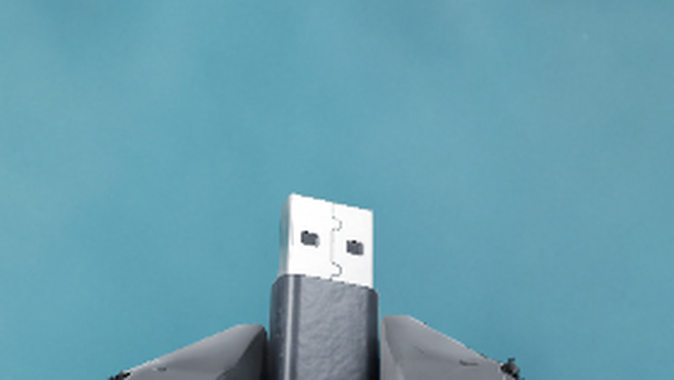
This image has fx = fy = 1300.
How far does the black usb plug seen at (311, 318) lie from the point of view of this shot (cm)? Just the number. 16.4
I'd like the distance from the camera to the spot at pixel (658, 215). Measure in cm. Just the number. 25.4
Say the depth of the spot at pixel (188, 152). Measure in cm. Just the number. 23.5
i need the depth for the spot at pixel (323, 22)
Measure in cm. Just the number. 25.8
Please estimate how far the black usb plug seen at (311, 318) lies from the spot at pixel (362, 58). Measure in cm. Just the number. 10.1
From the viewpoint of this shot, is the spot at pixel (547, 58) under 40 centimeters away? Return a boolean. True
